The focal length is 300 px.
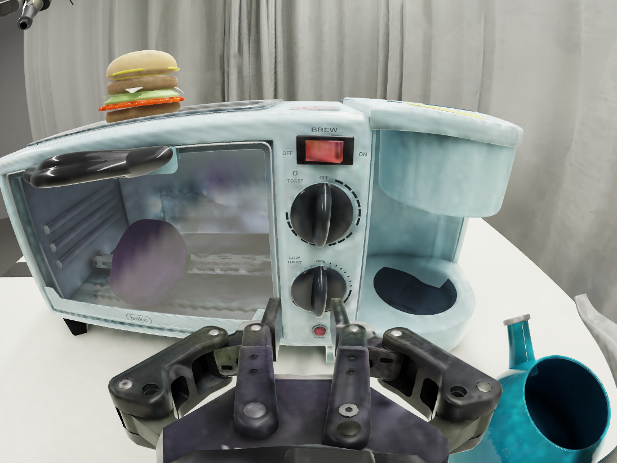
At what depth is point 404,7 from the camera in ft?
3.659

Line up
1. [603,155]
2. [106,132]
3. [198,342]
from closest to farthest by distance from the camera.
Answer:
[198,342], [106,132], [603,155]

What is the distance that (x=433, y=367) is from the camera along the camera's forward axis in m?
0.095

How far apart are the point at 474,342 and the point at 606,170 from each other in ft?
1.564

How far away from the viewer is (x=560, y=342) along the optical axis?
233 mm

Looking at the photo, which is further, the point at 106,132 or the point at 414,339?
the point at 106,132

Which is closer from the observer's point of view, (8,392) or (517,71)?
(8,392)

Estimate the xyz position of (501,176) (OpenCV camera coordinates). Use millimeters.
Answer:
(130, -38, 170)

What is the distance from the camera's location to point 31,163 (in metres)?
0.156

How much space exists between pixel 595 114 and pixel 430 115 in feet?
1.875

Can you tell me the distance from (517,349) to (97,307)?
34.7 centimetres

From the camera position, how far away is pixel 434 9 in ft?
2.960

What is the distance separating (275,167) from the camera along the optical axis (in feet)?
0.532

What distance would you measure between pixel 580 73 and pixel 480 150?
587 millimetres

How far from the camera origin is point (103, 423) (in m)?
0.166

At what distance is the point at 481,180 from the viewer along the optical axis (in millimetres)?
167

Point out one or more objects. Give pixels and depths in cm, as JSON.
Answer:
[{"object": "teal kettle", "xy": [511, 462], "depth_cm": 10.3}, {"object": "toy hamburger", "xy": [130, 80], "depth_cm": 18.7}]

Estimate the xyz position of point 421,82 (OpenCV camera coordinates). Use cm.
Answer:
(49.6, -65.9, 113.4)
